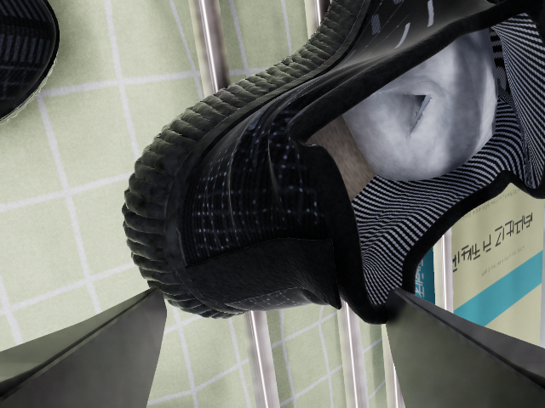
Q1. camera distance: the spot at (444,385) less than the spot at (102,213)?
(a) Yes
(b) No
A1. a

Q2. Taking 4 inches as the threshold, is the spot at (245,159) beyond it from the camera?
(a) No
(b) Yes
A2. b

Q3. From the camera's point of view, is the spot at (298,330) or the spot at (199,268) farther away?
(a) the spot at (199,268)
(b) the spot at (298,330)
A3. b

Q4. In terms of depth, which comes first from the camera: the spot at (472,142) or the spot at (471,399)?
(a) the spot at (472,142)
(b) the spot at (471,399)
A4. b

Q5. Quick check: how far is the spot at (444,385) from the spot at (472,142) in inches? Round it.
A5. 5 inches

